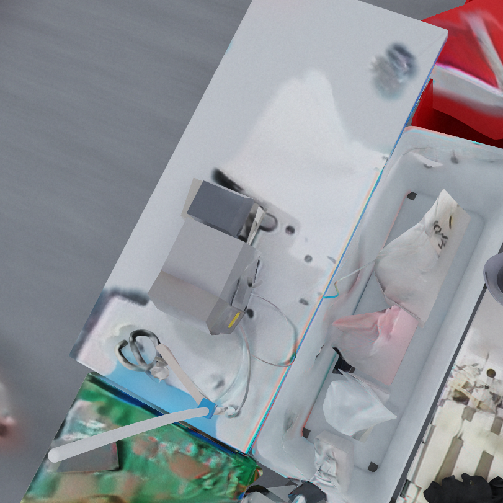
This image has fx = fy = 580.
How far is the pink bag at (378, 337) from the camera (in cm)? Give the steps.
True size ≈ 19.9 cm
Edges: (340, 316), (405, 352)
Size in the image = √((405 − 340)² + (352 − 316)²) = 74 px
Distance from the camera = focal length × true size / size in the image = 580 × 19.9 / 74 = 156.0 cm
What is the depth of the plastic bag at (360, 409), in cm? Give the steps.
True size ≈ 16.0 cm
Edges: (326, 393), (385, 421)
Size in the image = √((385 − 326)² + (421 − 393)²) = 65 px
Distance from the camera = focal length × true size / size in the image = 580 × 16.0 / 65 = 142.8 cm
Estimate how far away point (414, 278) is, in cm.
152.5
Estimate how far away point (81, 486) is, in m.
1.461
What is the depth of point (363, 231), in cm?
156.8
